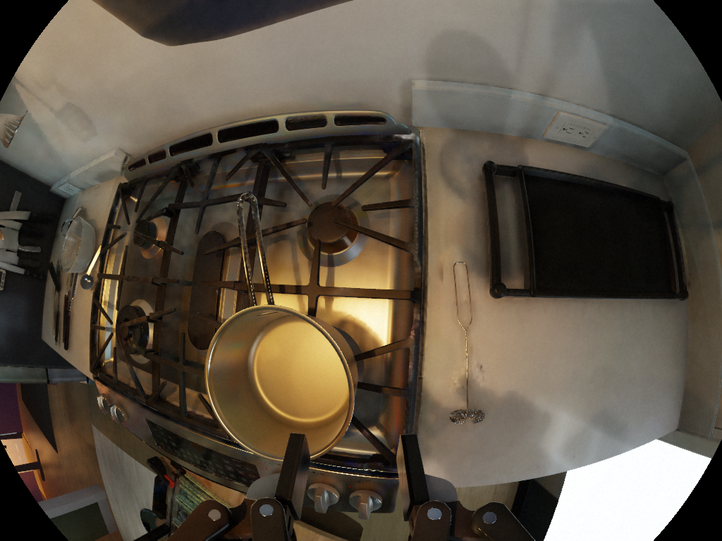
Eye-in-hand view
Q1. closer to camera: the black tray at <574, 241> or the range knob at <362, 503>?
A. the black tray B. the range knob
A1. B

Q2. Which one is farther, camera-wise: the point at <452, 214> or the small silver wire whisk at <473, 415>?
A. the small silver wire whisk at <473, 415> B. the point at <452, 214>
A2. B

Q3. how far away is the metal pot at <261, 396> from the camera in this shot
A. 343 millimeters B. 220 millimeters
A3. A

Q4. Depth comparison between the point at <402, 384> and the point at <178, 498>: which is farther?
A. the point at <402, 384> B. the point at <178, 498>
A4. B

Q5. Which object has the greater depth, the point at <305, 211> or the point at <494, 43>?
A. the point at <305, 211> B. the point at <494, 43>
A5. A

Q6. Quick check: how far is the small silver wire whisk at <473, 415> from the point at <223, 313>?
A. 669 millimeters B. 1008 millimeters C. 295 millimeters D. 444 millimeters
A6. D

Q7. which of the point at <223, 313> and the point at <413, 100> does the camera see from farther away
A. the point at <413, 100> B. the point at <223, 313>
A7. B

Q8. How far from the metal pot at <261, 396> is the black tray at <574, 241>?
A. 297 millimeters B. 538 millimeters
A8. B

